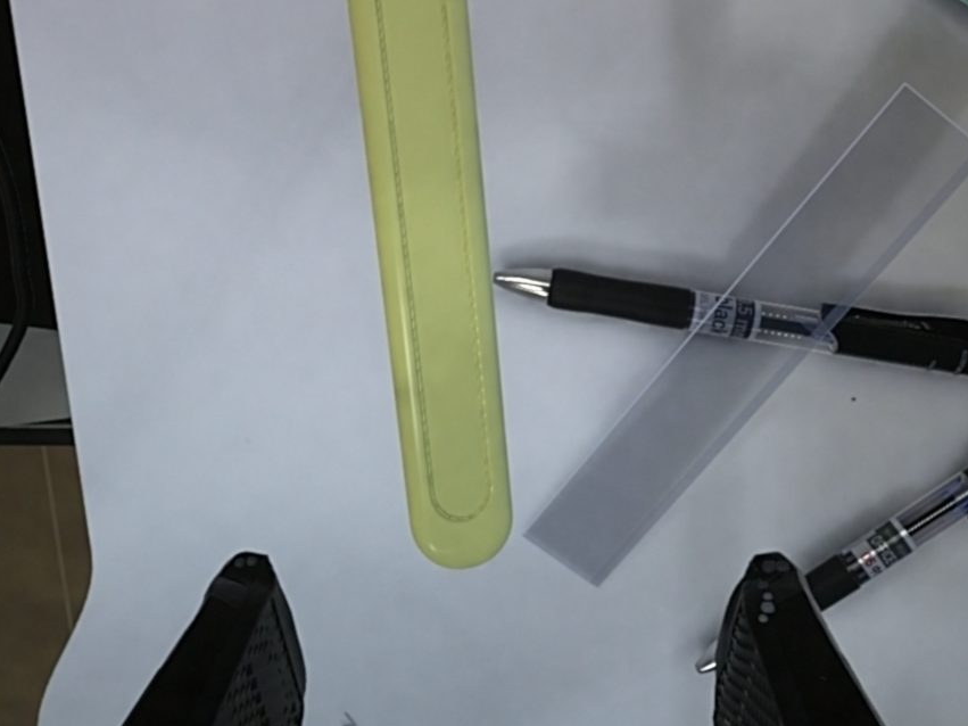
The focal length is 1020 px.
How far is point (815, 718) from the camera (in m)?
0.085
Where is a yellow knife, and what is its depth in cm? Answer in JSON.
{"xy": [418, 150], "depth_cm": 12.8}
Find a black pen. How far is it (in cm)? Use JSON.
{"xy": [870, 553], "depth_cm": 28.8}
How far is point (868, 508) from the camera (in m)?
0.297
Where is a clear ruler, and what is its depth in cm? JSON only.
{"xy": [909, 140], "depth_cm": 25.3}
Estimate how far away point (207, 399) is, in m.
0.290
